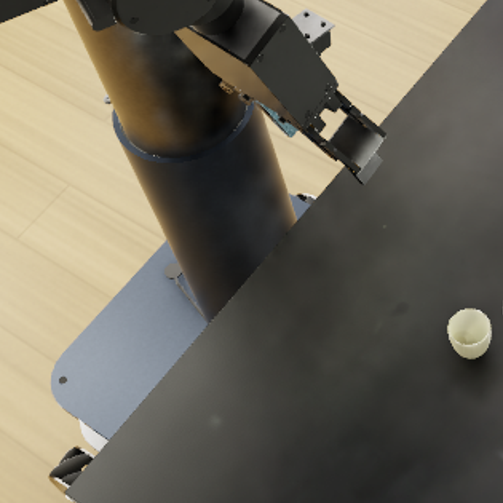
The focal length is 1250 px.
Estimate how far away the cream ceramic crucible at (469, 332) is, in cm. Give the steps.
True size ≈ 4.9 cm
Edge pixels: (469, 309), (469, 359)
Apparent size = 359 - 309 = 50 px
Distance from the camera = focal length * true size / apparent size = 1250 * 4.9 / 50 = 122.5 cm
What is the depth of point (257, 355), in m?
1.29
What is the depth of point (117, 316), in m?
1.89
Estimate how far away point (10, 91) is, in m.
2.56
